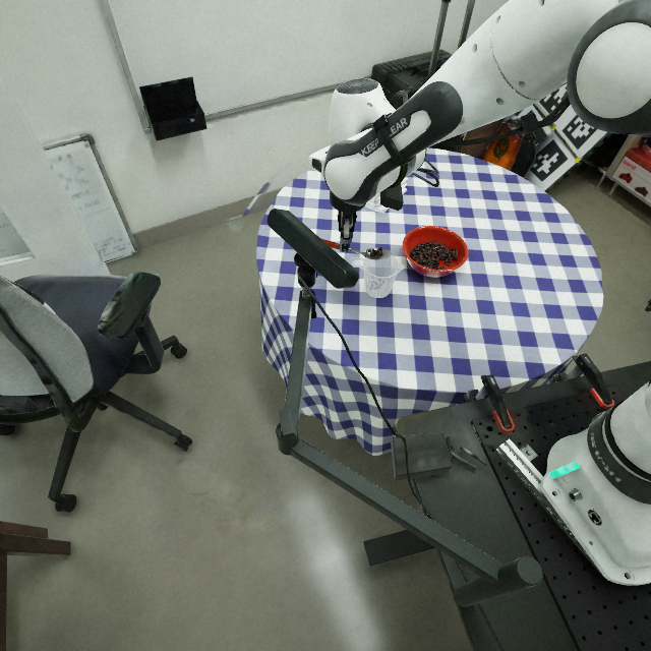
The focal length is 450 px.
**Question:** Which has the lower depth value, the spot at <554, 71> or the office chair at <55, 356>?
**Answer:** the spot at <554, 71>

**Question:** I'd like the distance from the camera to the spot at <478, 486>.
**Answer:** about 755 millimetres

**Question:** How far from the office chair at <55, 356> is the red bowl at <422, 233>?
**Answer:** about 948 millimetres

